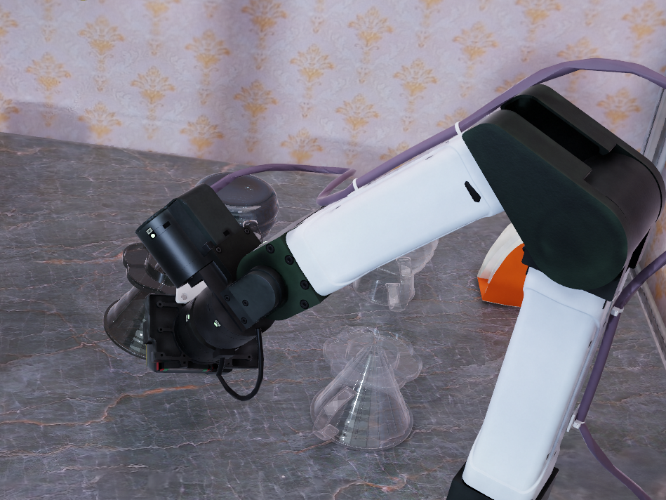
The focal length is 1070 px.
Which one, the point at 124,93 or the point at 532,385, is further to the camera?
the point at 124,93

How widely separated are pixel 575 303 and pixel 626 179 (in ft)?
0.274

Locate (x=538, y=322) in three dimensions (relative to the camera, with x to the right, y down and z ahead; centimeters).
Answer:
(13.6, 4.8, 70.0)

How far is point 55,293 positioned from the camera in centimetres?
120.4

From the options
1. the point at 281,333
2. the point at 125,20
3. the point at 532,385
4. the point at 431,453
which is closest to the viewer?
the point at 532,385

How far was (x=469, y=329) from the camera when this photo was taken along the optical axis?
1248mm

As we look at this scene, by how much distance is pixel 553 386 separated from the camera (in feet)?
2.352

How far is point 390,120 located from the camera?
150.0cm

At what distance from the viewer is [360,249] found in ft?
2.468

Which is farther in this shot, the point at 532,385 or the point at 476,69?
the point at 476,69

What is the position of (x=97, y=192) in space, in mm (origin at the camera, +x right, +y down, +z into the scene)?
(-309, -75, 1406)

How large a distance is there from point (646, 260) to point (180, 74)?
71.2 centimetres

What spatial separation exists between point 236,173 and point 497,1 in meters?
0.614

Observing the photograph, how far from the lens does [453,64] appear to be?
1456 millimetres

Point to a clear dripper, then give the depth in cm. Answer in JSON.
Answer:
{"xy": [370, 395], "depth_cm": 104.0}

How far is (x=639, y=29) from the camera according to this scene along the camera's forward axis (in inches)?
55.99

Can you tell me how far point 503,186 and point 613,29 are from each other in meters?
0.858

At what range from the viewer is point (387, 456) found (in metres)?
1.042
